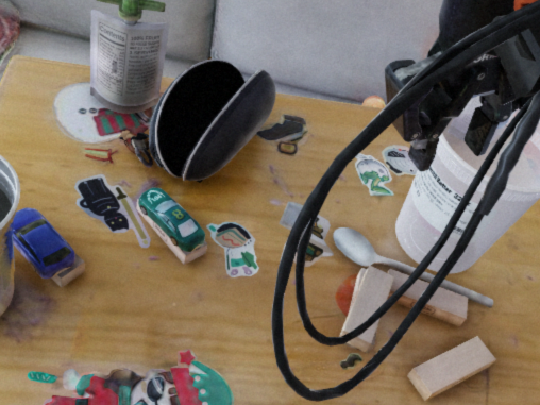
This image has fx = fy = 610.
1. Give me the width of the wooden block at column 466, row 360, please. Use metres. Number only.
0.026
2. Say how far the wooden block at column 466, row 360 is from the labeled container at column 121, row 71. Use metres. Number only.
0.419
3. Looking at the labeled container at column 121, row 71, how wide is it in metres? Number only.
0.073
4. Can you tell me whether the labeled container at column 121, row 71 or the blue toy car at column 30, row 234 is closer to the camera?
blue toy car
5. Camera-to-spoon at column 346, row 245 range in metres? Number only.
0.580
